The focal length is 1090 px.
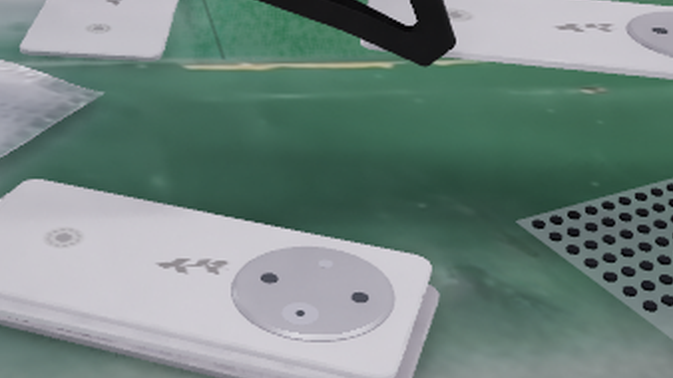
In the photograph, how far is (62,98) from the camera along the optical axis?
495mm

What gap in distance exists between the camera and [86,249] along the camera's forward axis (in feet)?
1.239

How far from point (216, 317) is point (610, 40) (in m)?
0.174

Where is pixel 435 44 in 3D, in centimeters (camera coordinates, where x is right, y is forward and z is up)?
(3.4, 37.3, 5.0)

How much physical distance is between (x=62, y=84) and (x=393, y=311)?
22.8 centimetres

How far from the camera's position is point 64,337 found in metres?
0.348

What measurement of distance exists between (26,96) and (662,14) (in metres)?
0.278

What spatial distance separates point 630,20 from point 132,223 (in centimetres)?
20.2

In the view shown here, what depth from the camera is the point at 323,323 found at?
1.141 ft

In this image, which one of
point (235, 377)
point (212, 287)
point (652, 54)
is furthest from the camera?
point (652, 54)

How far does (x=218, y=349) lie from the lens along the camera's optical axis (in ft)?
1.116

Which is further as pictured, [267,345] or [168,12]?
[168,12]

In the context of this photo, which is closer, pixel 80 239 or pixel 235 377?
pixel 235 377

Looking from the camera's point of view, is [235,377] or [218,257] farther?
[218,257]

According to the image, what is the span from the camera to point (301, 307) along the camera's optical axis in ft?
1.163

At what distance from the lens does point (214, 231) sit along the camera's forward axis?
15.50 inches

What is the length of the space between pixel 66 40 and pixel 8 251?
0.686ft

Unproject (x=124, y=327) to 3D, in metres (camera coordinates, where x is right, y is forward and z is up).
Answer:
(-0.067, 0.346, -0.044)

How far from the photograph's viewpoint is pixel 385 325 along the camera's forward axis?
13.85 inches

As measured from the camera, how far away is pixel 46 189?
41.1cm

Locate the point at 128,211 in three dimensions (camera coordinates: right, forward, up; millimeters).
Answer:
(-77, 401, -8)

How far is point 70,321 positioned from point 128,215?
0.203 ft

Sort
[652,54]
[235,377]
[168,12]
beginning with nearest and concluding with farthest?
[235,377], [652,54], [168,12]
